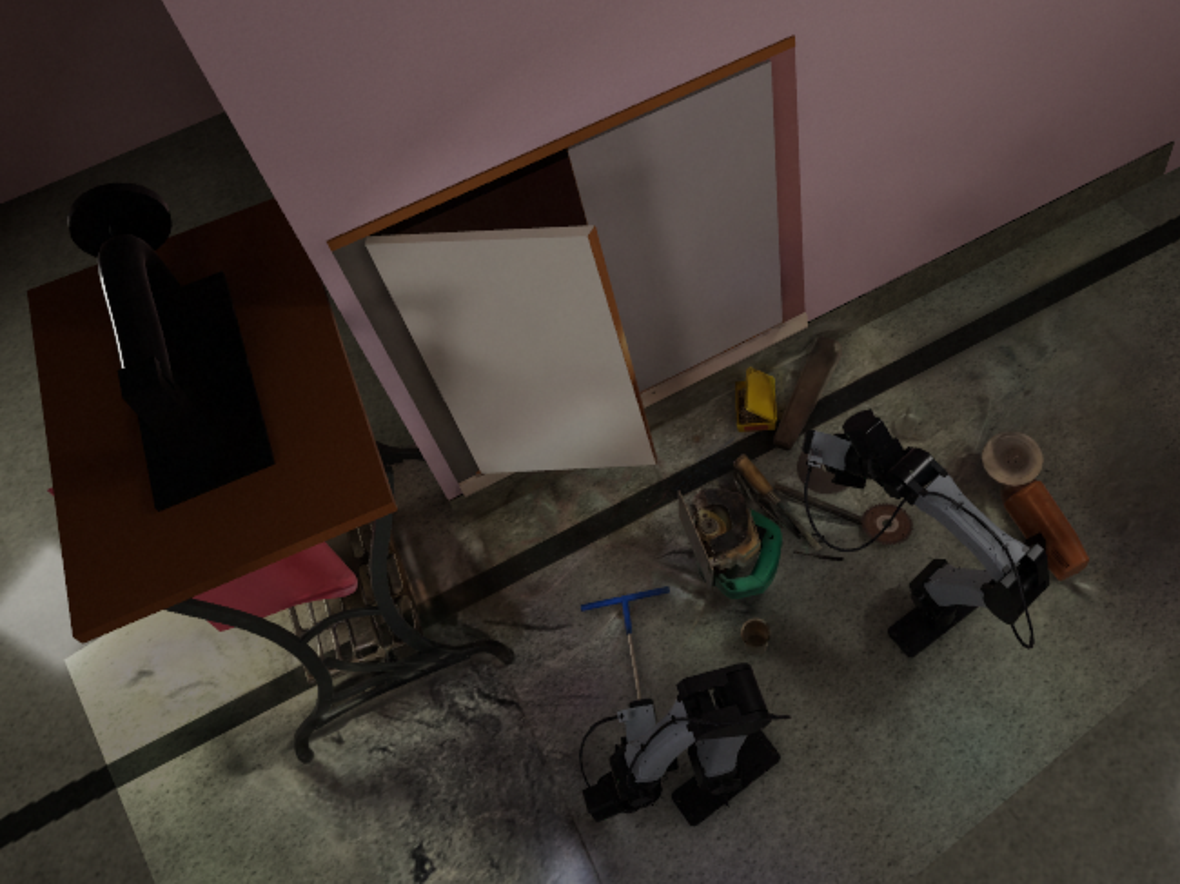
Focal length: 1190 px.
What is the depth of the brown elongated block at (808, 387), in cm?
265.3
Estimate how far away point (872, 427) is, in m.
1.940
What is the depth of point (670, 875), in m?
2.047
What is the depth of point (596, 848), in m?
2.084
